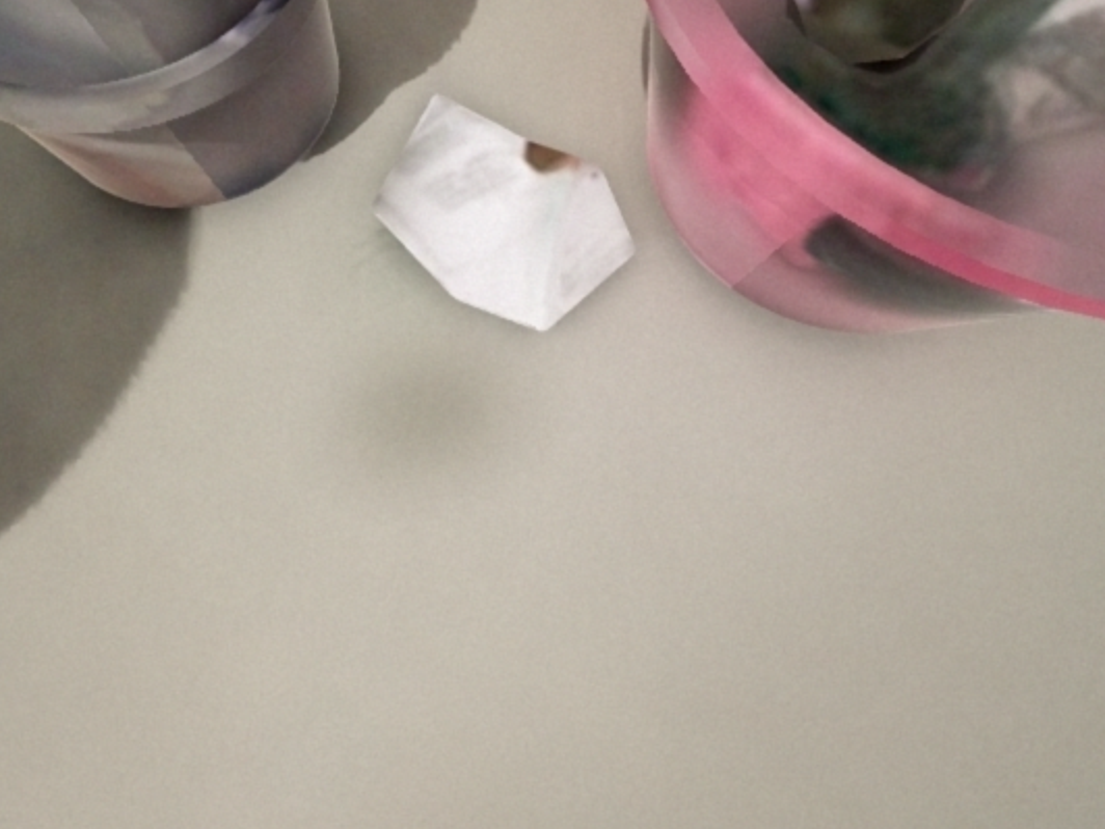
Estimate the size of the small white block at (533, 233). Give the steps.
Real span: about 6.4 cm
Edges: (390, 171), (614, 269)
Apparent span = sqrt((614 - 390)^2 + (269 - 171)^2) = 244 px
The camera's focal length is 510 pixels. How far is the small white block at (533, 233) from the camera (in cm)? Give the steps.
Depth = focal length * real span / apparent span = 510 * 6.4 / 244 = 13.4 cm
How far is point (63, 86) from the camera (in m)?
0.103
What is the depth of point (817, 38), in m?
0.103
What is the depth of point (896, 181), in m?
0.072
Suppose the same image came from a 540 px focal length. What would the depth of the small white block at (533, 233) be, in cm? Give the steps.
Depth = focal length * real span / apparent span = 540 * 6.4 / 244 = 14.2 cm
